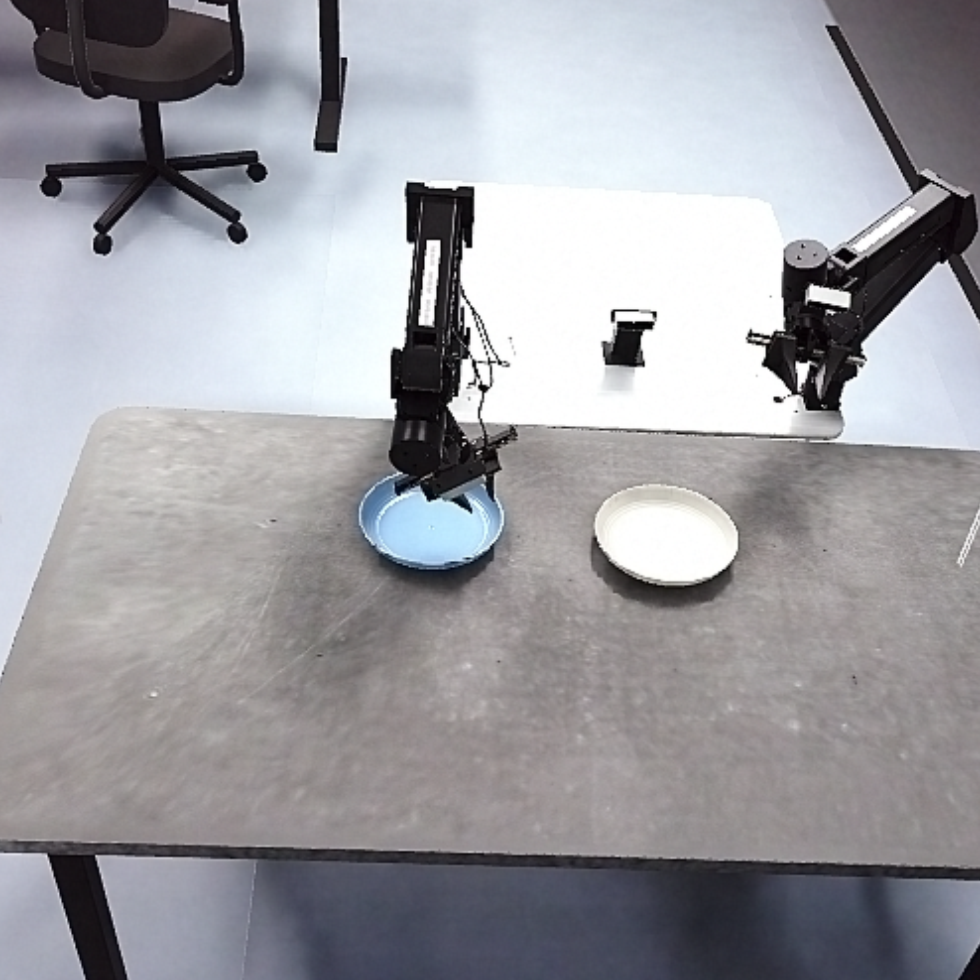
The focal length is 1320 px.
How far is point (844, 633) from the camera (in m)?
1.734
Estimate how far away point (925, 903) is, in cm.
233.2
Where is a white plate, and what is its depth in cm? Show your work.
Location: (625, 526)
Endpoints: (597, 535), (737, 535)
Span in pixels = 737 − 597 = 140 px
Actual span ≈ 19.5 cm
Depth = focal length × actual span ÷ span in pixels = 1320 × 19.5 ÷ 140 = 183.9 cm
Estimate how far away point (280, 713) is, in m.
1.558
